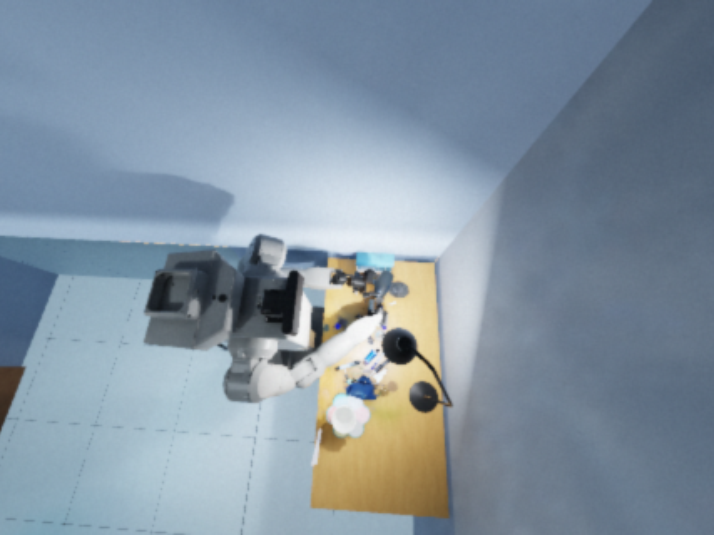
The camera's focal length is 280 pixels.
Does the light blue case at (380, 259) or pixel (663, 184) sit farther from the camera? the light blue case at (380, 259)
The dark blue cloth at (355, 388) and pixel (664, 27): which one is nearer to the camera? pixel (664, 27)
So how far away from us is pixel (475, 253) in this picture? 1159 mm
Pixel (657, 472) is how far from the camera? 463 mm
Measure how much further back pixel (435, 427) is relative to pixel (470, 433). 250 mm
